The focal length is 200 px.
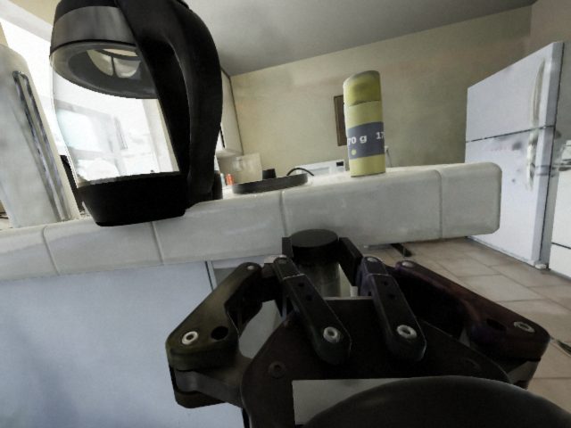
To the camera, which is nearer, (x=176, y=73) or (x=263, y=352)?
(x=263, y=352)

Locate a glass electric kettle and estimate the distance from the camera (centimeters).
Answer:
(136, 86), 19.1 centimeters

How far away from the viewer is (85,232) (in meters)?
0.246

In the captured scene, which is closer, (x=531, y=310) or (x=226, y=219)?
(x=226, y=219)

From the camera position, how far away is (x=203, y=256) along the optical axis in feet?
0.768

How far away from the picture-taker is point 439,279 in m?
0.103

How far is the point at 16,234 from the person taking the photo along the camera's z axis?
26.0 cm

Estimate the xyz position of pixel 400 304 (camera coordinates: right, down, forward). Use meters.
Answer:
(0.046, 0.036, 0.080)

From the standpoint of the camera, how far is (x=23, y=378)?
1.086 ft

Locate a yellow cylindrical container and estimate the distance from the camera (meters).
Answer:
[359,127], 0.303 meters

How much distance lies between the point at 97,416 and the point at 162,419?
118 mm

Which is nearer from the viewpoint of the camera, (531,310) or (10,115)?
(10,115)

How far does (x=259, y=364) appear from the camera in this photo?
64 mm

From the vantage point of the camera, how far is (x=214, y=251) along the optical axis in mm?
231

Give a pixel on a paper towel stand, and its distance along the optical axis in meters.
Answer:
[48, 174], 0.330 meters

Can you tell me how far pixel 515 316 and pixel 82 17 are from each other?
36.8cm

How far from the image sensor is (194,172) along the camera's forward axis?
211mm

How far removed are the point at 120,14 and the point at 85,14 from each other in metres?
0.028

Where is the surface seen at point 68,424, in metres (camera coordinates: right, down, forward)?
(-0.368, 0.357, 0.341)

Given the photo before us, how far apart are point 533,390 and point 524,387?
1.273m
